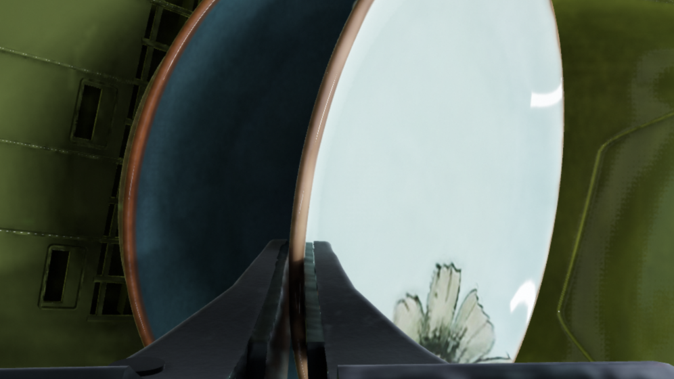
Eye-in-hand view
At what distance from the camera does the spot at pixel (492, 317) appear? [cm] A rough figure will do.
27
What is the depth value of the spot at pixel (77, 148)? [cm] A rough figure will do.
22
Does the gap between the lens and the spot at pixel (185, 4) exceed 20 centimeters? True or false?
True.
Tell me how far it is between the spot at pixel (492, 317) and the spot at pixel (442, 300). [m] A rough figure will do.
0.05
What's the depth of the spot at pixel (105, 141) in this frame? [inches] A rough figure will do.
9
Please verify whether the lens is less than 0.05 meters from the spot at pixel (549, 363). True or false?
True.
